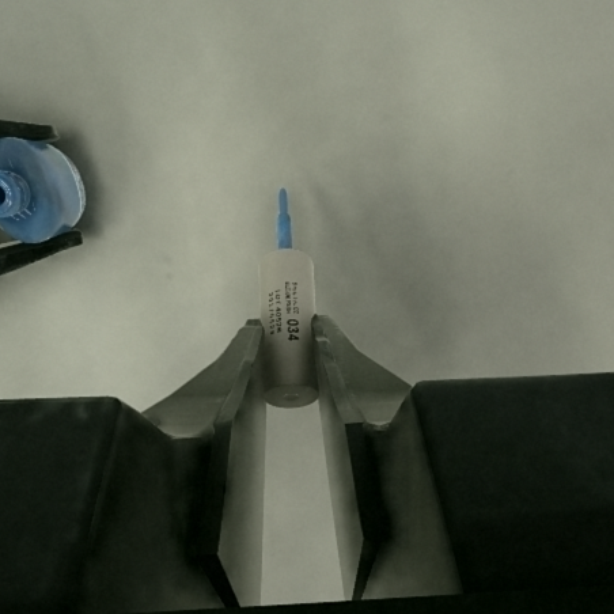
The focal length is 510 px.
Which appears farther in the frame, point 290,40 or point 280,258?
point 290,40

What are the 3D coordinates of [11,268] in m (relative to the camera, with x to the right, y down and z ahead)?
(-0.092, -0.012, 0.159)

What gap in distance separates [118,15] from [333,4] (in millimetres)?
77

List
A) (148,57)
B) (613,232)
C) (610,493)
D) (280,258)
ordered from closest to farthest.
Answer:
(610,493), (280,258), (148,57), (613,232)

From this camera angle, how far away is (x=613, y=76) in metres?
0.20

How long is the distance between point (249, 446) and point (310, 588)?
16.8 cm

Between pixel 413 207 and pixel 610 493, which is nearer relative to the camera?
pixel 610 493

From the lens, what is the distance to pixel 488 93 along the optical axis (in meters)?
0.19

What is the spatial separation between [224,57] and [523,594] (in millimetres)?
196

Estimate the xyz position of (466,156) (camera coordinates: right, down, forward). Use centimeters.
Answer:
(6.1, -5.7, 19.8)

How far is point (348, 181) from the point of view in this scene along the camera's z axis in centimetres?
19.7

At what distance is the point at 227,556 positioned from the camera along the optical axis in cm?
6.6

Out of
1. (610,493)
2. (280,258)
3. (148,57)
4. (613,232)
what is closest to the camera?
(610,493)

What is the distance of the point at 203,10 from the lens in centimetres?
18.4

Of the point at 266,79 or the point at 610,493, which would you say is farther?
the point at 266,79

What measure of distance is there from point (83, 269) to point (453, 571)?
0.20 meters

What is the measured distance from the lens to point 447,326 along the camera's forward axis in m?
0.21

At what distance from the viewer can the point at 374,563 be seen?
0.07 m

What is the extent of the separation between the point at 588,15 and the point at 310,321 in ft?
0.52

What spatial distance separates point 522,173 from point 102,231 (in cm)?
16.3

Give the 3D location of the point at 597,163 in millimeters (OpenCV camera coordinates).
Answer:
(112, -55, 200)

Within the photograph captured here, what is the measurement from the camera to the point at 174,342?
20.5cm

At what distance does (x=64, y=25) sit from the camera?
182 millimetres
